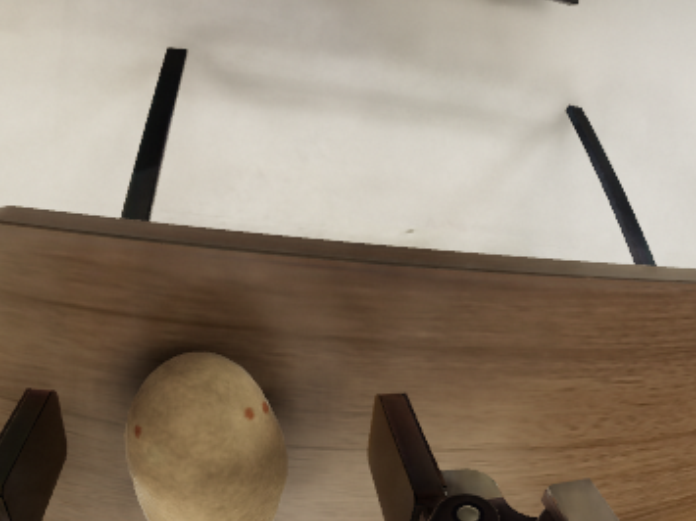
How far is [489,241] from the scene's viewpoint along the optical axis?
3.122ft

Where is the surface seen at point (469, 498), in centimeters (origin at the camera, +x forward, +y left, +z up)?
(9.4, -2.3, -4.4)

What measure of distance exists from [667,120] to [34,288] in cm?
112.3

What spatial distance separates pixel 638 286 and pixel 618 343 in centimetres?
2.0

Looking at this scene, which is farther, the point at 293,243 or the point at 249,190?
the point at 249,190

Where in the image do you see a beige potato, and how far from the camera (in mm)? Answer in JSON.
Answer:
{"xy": [202, 455], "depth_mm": 111}

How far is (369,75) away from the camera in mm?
811

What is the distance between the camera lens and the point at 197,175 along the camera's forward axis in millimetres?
814

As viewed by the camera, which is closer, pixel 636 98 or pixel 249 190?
pixel 249 190

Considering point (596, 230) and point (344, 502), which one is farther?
point (596, 230)

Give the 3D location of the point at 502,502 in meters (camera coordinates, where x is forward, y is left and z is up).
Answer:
(0.100, -0.032, -0.048)

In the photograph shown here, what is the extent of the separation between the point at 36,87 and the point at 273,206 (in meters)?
0.421

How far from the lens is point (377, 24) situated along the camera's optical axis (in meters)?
0.785

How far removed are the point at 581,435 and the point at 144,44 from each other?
768mm

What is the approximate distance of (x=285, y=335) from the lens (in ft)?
0.467

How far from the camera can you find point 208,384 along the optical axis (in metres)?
0.119

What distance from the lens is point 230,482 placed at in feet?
0.371

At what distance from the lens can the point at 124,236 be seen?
0.125 meters
